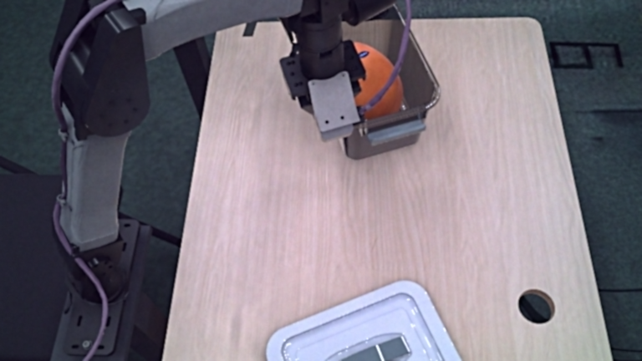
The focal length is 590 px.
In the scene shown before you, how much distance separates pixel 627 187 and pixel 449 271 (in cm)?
94.8

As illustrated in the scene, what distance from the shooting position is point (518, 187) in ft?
3.006

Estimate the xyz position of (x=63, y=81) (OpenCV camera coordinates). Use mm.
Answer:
(-243, -94, 563)

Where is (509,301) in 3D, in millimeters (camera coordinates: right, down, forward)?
(263, 168, 827)

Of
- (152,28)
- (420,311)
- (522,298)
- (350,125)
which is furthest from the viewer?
(522,298)

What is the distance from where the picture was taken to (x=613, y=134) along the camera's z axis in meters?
1.646

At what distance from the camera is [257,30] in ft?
3.647

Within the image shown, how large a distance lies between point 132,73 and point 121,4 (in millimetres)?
60

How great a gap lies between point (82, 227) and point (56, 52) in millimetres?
213

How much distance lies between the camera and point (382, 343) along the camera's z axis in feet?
2.591

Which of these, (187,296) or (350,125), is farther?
(187,296)

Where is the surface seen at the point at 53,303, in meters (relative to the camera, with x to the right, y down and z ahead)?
(-0.459, 0.212, 1.020)

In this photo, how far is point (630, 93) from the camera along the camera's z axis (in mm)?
1714

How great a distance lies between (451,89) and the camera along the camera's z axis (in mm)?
1018

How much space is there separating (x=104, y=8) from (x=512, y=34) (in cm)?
78.2

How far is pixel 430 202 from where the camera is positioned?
911mm

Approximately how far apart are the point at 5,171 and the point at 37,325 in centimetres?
85.1

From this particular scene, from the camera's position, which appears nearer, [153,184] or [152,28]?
[152,28]

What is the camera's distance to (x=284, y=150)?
0.973 m

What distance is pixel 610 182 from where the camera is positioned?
61.88 inches

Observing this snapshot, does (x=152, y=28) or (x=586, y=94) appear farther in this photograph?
(x=586, y=94)

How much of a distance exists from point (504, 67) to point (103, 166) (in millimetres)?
708

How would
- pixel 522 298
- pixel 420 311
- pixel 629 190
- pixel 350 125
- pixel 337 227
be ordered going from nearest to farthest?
1. pixel 350 125
2. pixel 420 311
3. pixel 337 227
4. pixel 522 298
5. pixel 629 190
